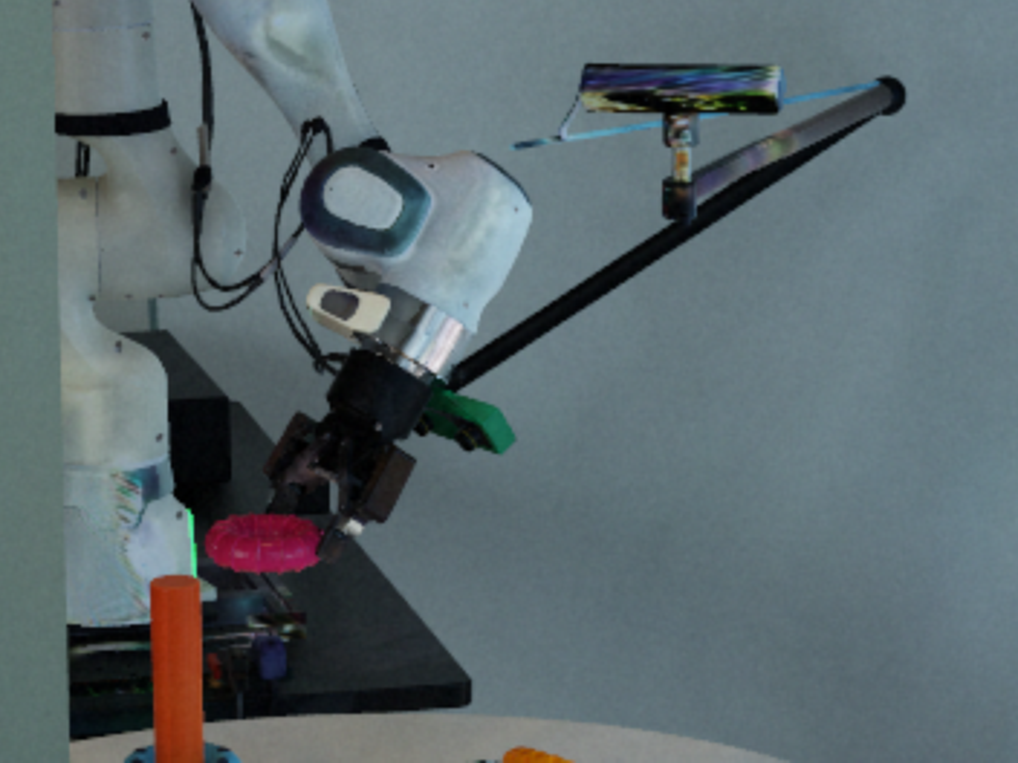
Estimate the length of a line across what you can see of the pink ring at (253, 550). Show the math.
True span ~ 9.0 cm
Opposite edges: (205, 543), (318, 543)
Span in pixels = 318 - 205 = 113 px
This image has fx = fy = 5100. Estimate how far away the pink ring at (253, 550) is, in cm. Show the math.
Depth = focal length * true span / span in pixels = 5100 * 9.0 / 113 = 406.2 cm
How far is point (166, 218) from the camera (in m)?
4.44
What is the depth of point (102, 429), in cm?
446.2
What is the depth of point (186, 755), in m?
3.95
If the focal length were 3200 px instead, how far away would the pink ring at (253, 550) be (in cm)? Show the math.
Depth = focal length * true span / span in pixels = 3200 * 9.0 / 113 = 254.9 cm
